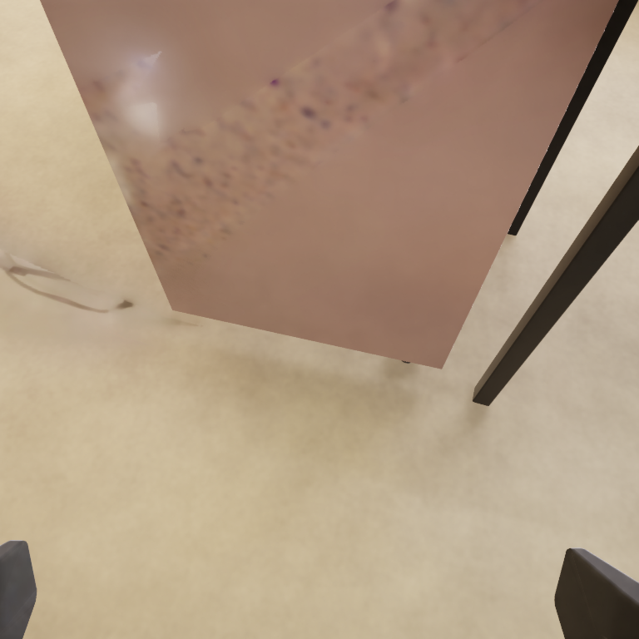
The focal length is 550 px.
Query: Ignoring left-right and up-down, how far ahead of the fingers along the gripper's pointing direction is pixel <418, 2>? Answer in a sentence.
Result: Ignoring sideways offset, pixel <418, 2> is ahead of the fingertips along the approach axis by 0.404 m.
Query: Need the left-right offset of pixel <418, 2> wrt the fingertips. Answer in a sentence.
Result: The side offset from the fingertips to pixel <418, 2> works out to 0.088 m right.
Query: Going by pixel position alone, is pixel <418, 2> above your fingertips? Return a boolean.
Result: True.
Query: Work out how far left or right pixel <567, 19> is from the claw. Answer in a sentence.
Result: Measured sideways from the fingers, the position of pixel <567, 19> is 0.196 m right.
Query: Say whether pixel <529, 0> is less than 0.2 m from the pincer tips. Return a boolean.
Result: False
